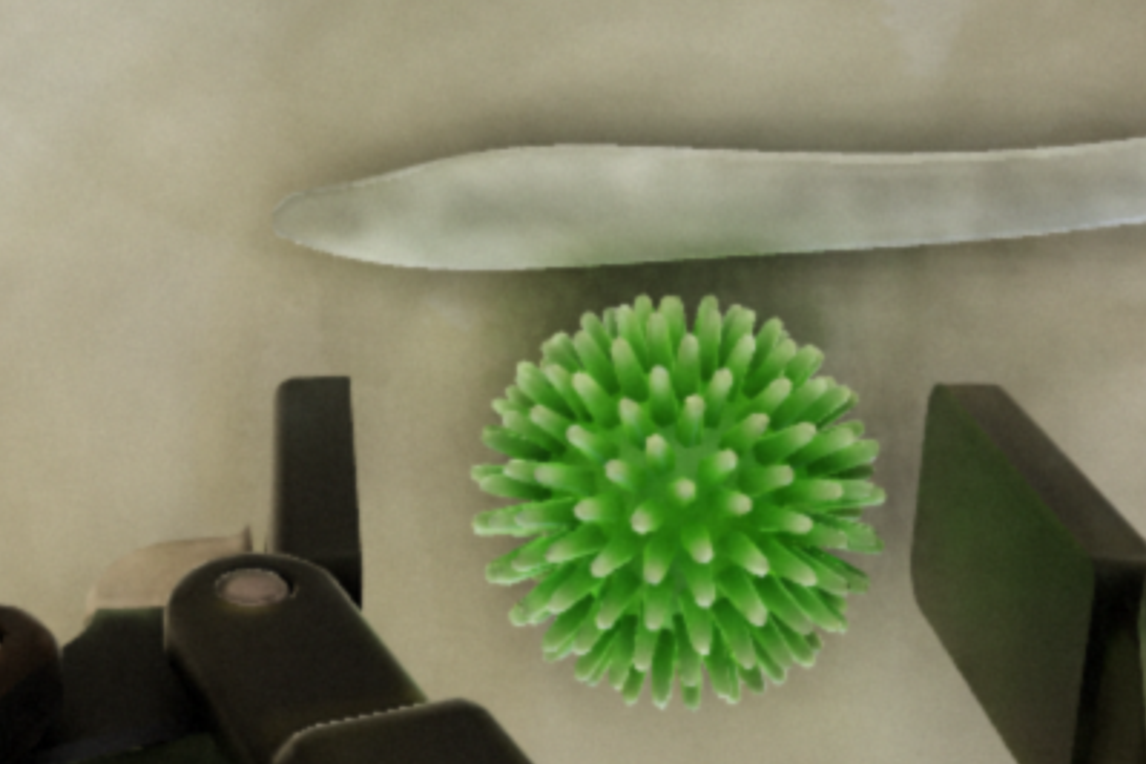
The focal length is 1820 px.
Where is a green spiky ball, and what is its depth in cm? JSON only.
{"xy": [630, 570], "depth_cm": 15.8}
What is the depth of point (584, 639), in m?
0.16
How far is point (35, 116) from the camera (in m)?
0.17
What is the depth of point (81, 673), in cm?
11.9
